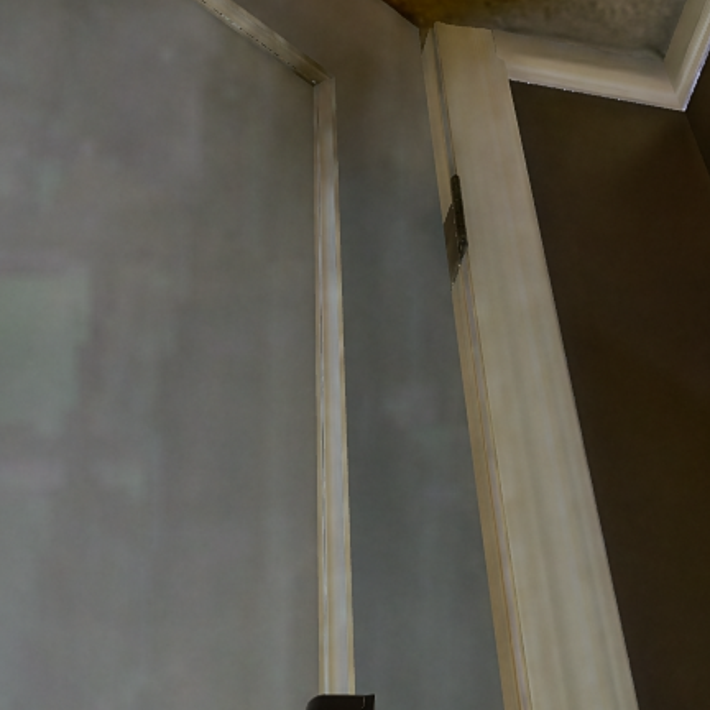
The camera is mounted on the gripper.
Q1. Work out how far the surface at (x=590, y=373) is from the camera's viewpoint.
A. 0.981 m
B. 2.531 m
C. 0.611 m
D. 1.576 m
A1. A. 0.981 m

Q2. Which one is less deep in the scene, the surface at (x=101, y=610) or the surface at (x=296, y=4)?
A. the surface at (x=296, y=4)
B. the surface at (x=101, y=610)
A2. B. the surface at (x=101, y=610)

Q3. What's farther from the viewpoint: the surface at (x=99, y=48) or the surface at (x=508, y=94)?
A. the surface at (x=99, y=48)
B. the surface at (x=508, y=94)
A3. B. the surface at (x=508, y=94)

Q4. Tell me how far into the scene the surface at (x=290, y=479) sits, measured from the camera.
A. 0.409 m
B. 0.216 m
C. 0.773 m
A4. C. 0.773 m

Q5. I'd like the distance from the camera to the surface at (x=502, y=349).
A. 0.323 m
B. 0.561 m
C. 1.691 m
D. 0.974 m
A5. D. 0.974 m

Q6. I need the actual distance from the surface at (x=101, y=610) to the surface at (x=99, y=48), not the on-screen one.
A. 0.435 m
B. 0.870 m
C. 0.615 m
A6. A. 0.435 m

